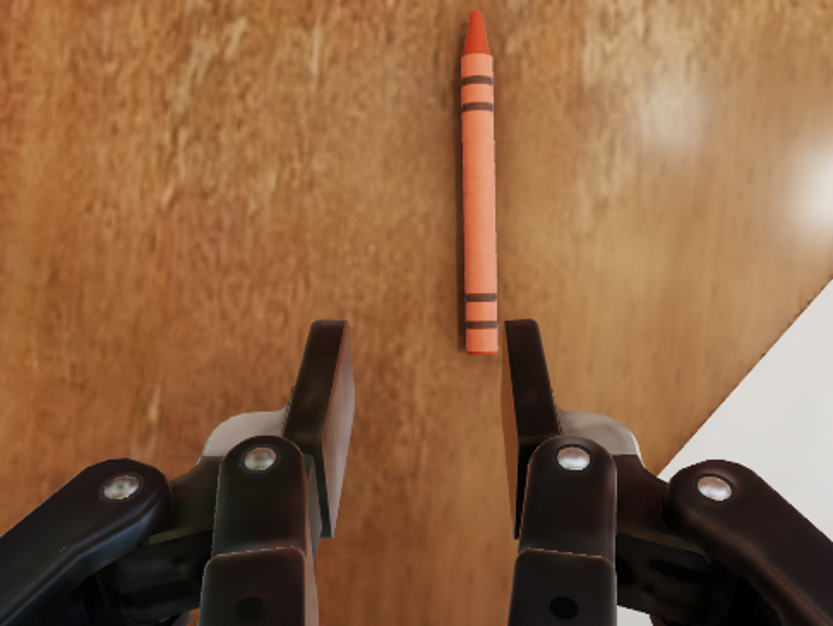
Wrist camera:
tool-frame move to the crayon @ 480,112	Right: 1.3 cm, up: 2.9 cm, forward: 6.8 cm
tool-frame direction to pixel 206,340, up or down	Down
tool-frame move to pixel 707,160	Right: 7.1 cm, up: 1.6 cm, forward: 6.9 cm
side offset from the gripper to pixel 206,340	Left: 5.8 cm
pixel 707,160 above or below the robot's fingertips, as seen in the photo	Above
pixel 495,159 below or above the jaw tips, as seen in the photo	Above
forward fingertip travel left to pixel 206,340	4.7 cm
